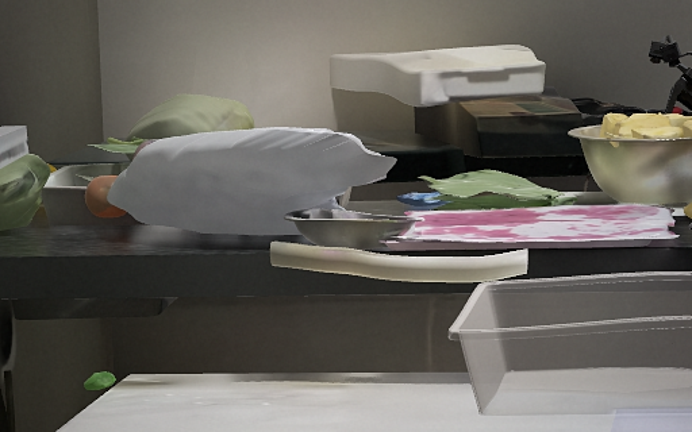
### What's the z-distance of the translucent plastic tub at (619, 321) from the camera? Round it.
2.9 meters.

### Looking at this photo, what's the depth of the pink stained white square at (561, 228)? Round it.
3.3 meters.

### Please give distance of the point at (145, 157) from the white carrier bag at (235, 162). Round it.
0.2 meters.

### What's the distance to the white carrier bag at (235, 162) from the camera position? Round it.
3.3 meters.

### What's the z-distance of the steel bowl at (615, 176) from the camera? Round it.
3.6 meters.

